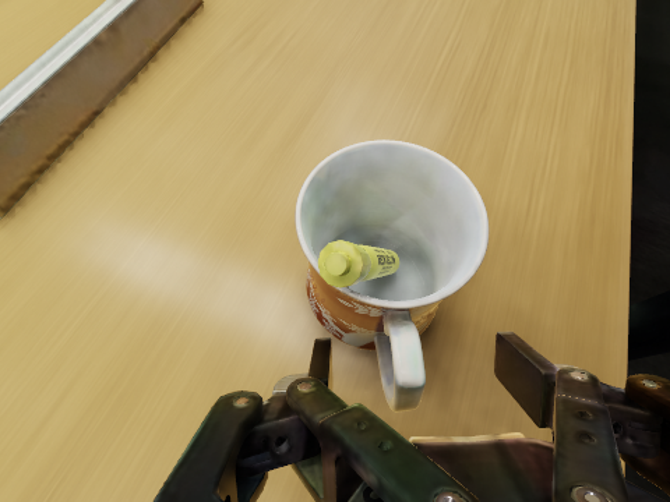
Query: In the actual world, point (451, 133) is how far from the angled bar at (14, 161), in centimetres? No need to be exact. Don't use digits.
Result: thirty-five centimetres
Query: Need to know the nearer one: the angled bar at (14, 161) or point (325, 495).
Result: point (325, 495)
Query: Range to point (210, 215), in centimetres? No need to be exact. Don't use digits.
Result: twenty-seven centimetres
